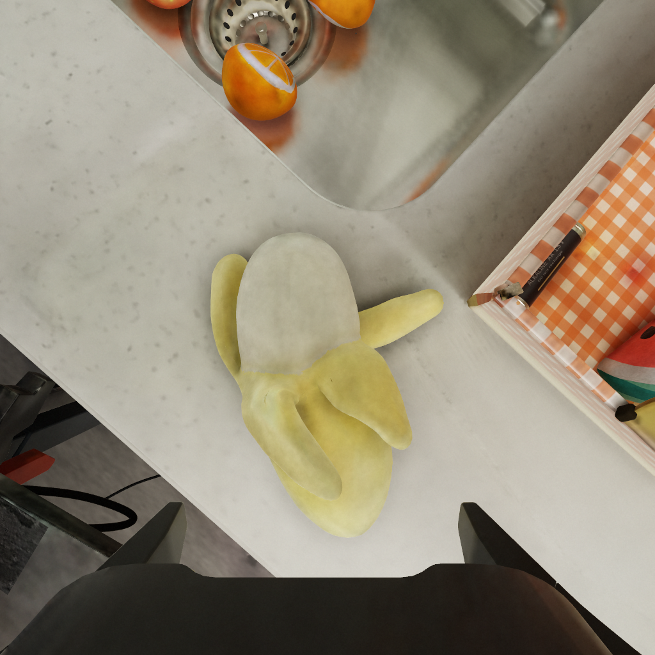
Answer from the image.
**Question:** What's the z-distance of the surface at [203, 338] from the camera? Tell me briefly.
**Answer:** That's 0.233 m.

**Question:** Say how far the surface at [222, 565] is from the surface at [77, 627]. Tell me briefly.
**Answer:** 1.190 m or so.

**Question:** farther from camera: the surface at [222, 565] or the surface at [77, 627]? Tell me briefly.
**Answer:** Looks like the surface at [222, 565].

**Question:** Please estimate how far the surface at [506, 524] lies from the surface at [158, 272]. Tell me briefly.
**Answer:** About 0.208 m.

